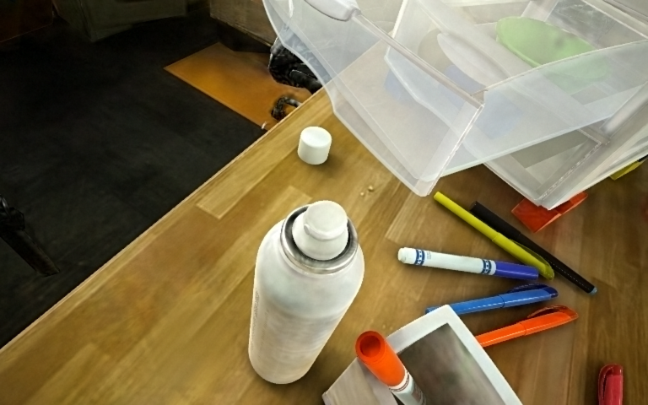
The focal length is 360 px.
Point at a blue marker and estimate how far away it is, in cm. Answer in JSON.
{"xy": [484, 305], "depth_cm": 31.1}
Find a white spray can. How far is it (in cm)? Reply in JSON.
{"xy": [325, 277], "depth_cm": 13.8}
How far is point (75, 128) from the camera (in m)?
1.334
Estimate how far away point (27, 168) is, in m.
1.191
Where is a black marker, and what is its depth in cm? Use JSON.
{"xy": [568, 272], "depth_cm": 35.3}
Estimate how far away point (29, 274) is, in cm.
98.5
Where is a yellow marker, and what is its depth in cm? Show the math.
Pixel: (461, 213)
Edge pixels: (435, 194), (495, 237)
Size in pixels = sqrt((495 - 435)^2 + (237 - 194)^2) = 74 px
Physical size: about 7.4 cm
Distance from the camera = focal length * physical size / size in pixels = 360 * 7.4 / 74 = 36.0 cm
